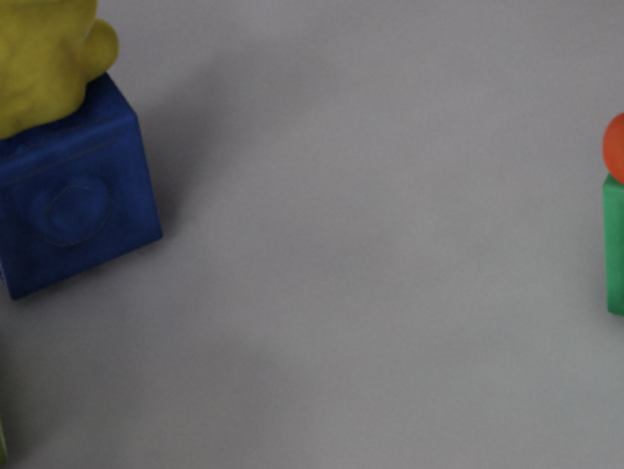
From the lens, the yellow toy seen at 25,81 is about 76.2 cm away.
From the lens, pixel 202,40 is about 88.1 cm away.
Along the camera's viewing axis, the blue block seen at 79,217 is 79.0 cm out.
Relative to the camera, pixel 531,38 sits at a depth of 86.1 cm.
